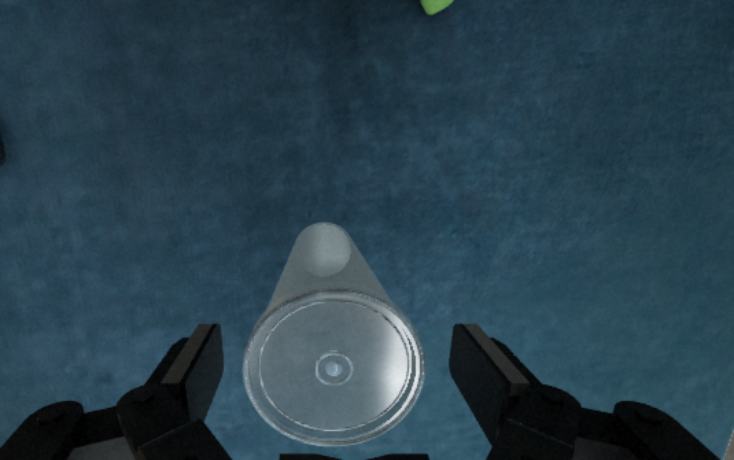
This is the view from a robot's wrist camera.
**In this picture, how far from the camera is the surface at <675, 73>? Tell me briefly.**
That's 261 mm.

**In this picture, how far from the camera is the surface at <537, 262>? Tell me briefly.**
That's 279 mm.

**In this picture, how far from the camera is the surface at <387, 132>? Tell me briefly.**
That's 242 mm.

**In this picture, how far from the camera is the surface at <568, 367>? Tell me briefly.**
That's 304 mm.

